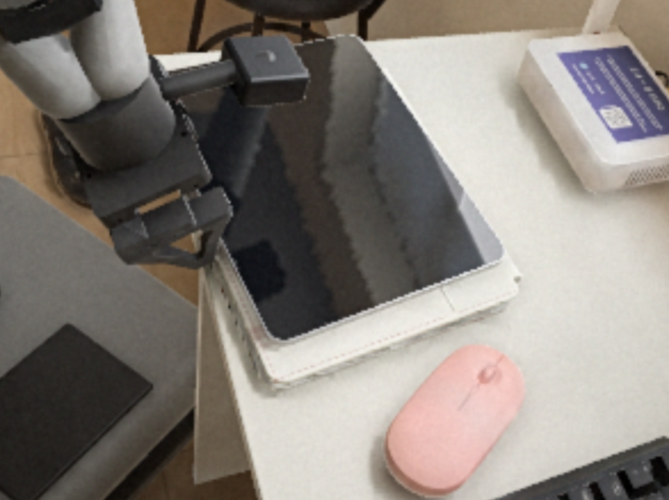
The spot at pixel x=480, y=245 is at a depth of 605 millimetres.
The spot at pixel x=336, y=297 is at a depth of 569 millimetres.
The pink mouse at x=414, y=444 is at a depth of 515 millimetres.
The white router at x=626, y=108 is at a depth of 688 millimetres.
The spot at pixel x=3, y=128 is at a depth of 1661 millimetres.
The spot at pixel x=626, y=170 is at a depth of 658 millimetres.
